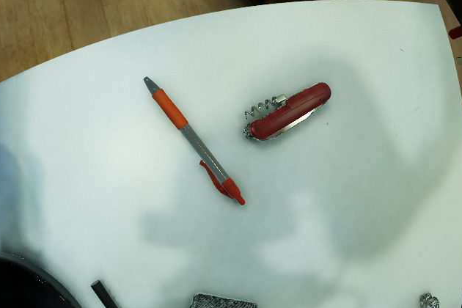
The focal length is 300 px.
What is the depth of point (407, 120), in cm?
29.1
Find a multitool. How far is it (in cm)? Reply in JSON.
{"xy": [430, 305], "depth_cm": 32.0}
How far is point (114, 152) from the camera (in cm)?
25.9
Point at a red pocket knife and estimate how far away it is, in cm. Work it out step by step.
Position in the image: (302, 105)
Edge pixels: (279, 95), (294, 126)
Size in pixels = sqrt((294 - 279)^2 + (126 - 95)^2) = 34 px
True size ≈ 3.1 cm
Distance from the camera = focal length * true size / size in pixels = 300 * 3.1 / 34 = 27.4 cm
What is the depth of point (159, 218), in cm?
27.6
